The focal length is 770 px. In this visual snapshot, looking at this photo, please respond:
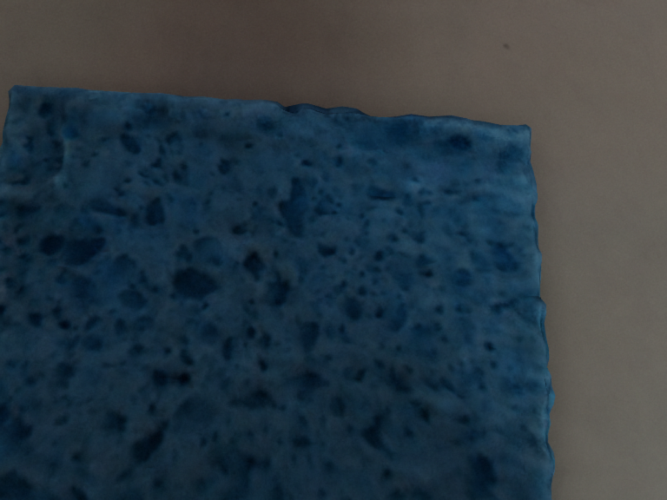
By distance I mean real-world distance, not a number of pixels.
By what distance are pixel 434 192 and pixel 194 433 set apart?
0.05 metres

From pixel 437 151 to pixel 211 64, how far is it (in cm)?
7.2

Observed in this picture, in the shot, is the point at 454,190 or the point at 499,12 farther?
the point at 499,12

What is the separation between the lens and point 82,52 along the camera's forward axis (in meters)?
0.16

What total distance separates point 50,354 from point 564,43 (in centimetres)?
13.0

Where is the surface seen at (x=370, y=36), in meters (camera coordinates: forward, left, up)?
(0.170, -0.008, 0.047)

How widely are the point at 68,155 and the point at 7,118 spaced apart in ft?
0.04

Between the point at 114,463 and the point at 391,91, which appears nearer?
the point at 114,463

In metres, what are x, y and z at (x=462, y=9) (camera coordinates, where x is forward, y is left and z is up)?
(0.174, -0.029, 0.054)

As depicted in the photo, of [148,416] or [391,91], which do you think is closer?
[148,416]

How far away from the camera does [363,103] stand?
0.539 feet

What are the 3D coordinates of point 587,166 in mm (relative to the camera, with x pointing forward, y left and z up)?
(163, -54, 18)

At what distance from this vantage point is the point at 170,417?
96 mm

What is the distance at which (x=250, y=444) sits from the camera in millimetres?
95

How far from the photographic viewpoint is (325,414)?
3.84 inches

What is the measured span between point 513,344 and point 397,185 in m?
0.03

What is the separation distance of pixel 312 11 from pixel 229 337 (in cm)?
9.6

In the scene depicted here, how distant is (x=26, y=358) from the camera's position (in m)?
0.10

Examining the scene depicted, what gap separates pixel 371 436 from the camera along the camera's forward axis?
9.8 cm

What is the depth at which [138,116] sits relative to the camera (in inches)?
4.32

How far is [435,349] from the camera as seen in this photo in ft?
0.33
